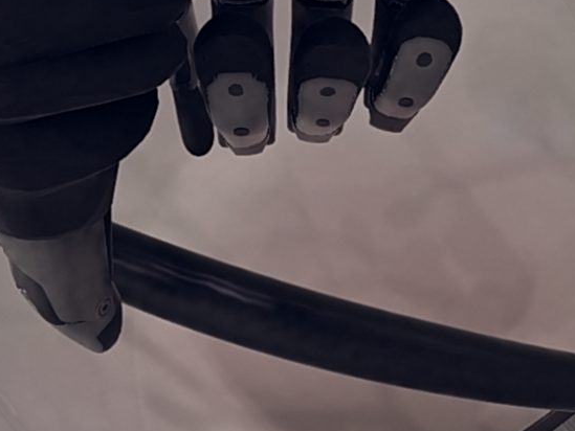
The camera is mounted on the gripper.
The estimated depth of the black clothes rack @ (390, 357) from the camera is 10.6 cm.
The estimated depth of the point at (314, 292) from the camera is 11.4 cm.
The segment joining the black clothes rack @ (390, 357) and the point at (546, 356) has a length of 5.6 cm.
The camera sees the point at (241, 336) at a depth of 10.6 cm.
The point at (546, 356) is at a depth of 11.2 cm.
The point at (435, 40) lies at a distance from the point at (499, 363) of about 9.6 cm.
